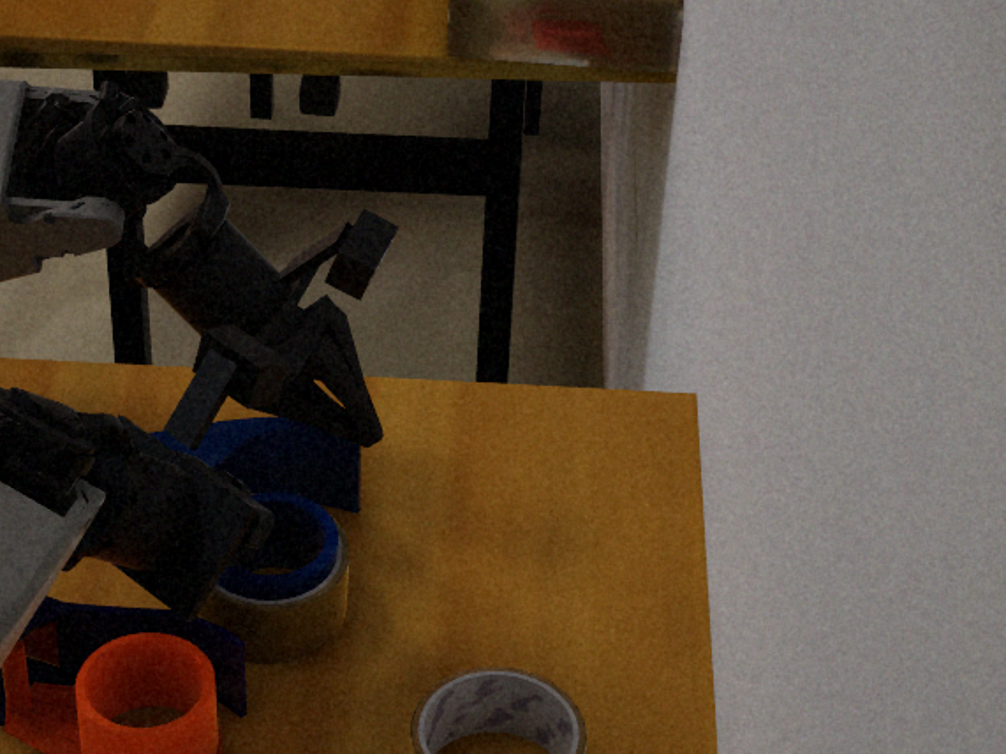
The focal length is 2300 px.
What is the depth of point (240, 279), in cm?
127.0
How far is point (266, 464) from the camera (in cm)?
135.5
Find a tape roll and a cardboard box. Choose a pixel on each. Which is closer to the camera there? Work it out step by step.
Tape roll: pixel (545, 703), depth: about 120.9 cm
Cardboard box: pixel (481, 13), depth: about 173.9 cm
Compare the depths: 120.9 < 173.9
Answer: tape roll
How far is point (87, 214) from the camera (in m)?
1.231
